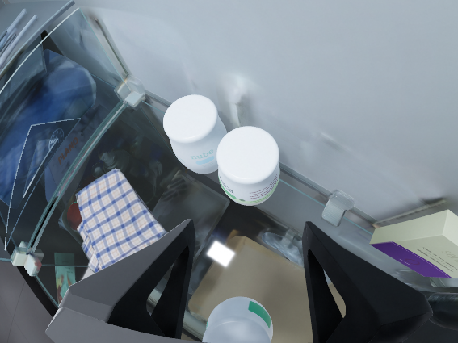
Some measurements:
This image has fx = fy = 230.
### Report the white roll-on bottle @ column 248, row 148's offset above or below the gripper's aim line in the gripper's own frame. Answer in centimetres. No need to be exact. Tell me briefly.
You'd move 2 centimetres up.

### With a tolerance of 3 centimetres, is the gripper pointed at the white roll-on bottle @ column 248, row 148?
Yes

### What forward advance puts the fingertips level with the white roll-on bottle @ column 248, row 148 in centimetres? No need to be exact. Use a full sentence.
The gripper's remaining advance to be level with the white roll-on bottle @ column 248, row 148 is 6 centimetres.

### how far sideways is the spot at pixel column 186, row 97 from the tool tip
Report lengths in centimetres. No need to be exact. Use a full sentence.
Centering the tool tip on the spot at pixel column 186, row 97 calls for a sideways translation of 5 centimetres to the left.

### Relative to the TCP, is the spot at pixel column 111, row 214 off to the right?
No

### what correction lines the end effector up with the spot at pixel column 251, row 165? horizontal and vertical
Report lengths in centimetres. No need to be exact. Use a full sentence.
Depth aside, aligning with the spot at pixel column 251, row 165 needs a move of 0 centimetres to the right and 1 centimetre up.

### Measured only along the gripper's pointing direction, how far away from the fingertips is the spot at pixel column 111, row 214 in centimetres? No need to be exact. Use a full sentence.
The approach-axis offset between the TCP and the spot at pixel column 111, row 214 is 8 centimetres.

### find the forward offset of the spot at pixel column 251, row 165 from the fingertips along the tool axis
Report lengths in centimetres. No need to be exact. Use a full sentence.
The forward distance from the fingertips along the tool axis to the spot at pixel column 251, row 165 is 5 centimetres.

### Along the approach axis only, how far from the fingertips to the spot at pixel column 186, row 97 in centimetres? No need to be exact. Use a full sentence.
The gripper's remaining advance to be level with the spot at pixel column 186, row 97 is 10 centimetres.

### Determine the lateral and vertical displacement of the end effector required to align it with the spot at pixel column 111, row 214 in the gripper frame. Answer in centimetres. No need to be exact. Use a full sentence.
The gripper should go 16 centimetres to the left and 6 centimetres down.

